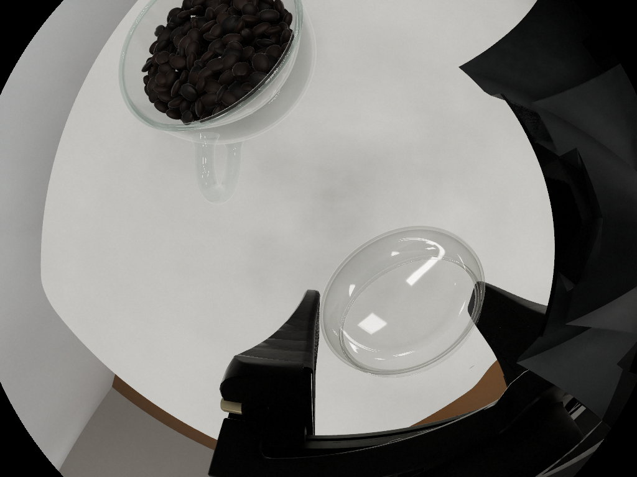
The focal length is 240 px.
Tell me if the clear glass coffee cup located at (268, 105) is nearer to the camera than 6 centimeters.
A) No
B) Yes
A
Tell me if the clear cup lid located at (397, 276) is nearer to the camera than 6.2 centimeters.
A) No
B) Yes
A
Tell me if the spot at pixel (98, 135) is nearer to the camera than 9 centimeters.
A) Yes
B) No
B
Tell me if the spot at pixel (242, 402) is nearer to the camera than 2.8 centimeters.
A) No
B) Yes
A
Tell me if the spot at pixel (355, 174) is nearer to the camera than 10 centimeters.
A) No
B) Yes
A
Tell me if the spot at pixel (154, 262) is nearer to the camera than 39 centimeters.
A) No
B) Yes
B
